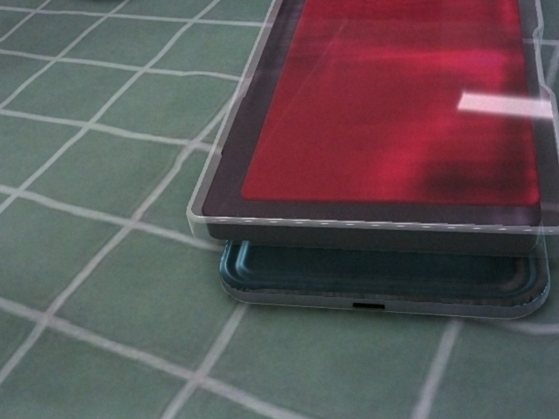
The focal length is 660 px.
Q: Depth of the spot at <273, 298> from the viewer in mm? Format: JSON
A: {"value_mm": 158}
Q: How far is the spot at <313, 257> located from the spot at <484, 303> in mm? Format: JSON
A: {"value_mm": 39}
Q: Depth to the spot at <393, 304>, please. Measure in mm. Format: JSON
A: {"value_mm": 152}
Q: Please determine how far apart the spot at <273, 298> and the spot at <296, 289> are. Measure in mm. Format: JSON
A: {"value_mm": 6}
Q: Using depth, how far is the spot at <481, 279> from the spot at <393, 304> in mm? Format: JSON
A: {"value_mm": 19}
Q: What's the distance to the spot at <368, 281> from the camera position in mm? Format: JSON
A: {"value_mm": 154}
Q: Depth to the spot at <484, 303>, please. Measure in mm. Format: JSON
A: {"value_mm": 148}
